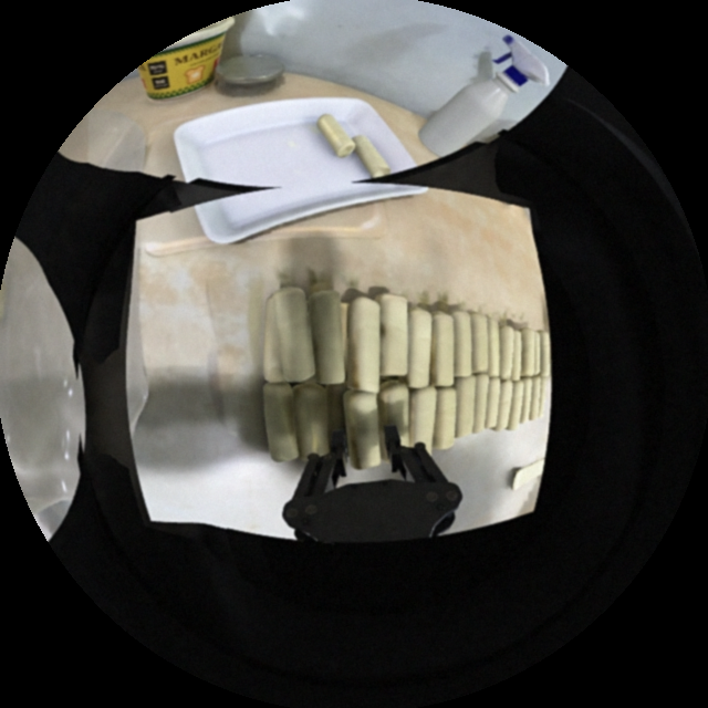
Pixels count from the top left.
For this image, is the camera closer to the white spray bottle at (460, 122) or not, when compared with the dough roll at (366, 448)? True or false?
False.
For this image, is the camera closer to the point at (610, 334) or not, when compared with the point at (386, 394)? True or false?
True.
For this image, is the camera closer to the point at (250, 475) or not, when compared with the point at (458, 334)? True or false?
True.
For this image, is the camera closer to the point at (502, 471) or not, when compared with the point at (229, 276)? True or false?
False.
